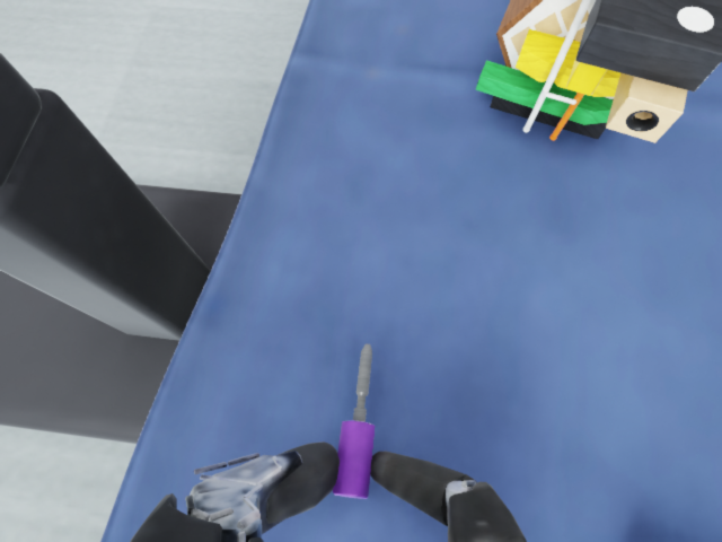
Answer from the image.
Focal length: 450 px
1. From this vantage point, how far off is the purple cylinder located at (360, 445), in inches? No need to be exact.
About 7 in.
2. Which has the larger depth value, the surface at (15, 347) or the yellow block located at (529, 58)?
The surface at (15, 347).
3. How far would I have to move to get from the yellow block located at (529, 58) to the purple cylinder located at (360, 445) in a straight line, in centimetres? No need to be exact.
About 19 cm.
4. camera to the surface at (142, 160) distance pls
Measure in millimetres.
About 1143 mm.
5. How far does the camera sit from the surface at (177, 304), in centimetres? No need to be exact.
About 76 cm.
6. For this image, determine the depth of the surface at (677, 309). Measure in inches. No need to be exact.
About 9 in.
